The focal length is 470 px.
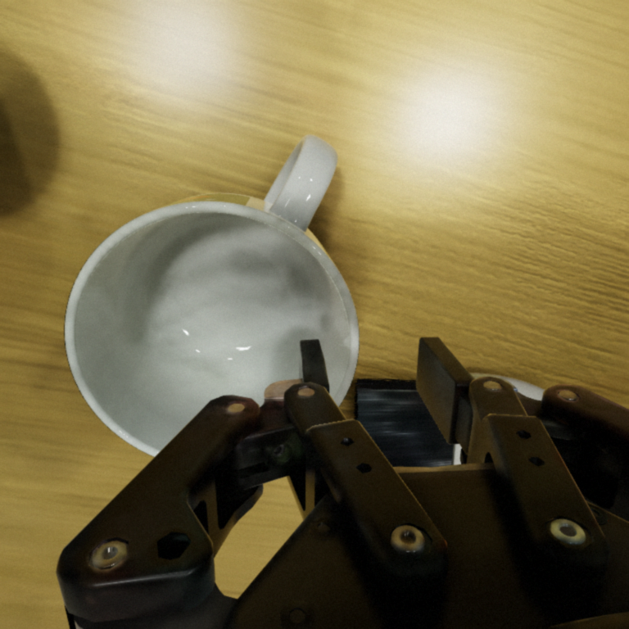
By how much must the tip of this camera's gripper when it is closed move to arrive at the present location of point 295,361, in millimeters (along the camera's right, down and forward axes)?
(-31, 10, 94)

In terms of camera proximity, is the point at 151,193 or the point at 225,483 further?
the point at 151,193

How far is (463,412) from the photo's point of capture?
0.438 feet

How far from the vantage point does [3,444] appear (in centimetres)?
29.7

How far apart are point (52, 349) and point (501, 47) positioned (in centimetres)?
30.4

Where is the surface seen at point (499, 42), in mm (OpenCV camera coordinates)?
(97, -142, 243)

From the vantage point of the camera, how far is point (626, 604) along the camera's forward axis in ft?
0.23

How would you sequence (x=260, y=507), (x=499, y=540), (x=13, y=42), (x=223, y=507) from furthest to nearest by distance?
(x=260, y=507) → (x=13, y=42) → (x=223, y=507) → (x=499, y=540)

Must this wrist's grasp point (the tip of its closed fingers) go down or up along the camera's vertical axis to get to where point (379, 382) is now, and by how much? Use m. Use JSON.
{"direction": "down", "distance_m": 0.027}

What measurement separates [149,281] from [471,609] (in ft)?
0.74

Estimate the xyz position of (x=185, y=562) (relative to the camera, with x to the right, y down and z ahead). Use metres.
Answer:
(-0.020, 0.039, 0.073)

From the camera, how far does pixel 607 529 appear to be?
8.2cm

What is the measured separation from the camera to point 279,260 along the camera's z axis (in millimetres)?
263

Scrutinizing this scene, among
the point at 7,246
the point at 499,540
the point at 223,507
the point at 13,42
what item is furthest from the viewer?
the point at 7,246

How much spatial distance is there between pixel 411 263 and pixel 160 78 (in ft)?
0.55

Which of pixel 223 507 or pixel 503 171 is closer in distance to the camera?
pixel 223 507

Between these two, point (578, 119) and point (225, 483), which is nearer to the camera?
point (225, 483)

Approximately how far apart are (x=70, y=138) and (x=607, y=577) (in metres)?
0.28

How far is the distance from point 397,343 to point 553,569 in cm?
22.7

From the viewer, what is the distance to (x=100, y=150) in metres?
0.24

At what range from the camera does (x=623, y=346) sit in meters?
0.31

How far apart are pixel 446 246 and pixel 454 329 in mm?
54

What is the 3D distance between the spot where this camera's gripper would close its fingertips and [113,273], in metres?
0.12

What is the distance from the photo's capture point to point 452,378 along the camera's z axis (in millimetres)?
138

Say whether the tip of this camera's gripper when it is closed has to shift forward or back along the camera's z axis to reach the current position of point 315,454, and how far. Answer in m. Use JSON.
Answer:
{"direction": "back", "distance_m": 0.076}

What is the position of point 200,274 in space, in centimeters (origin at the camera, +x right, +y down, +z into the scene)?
(-6.5, -2.2, 26.3)

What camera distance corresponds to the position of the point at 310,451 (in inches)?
3.97
